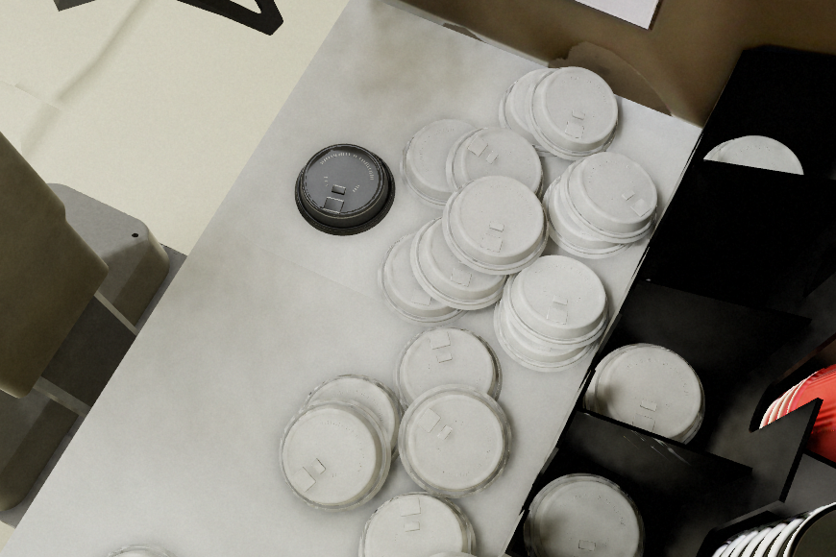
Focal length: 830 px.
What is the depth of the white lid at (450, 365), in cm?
64.2
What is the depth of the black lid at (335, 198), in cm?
69.2
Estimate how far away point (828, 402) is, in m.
0.443
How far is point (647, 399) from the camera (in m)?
0.592
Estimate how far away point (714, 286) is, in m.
0.661
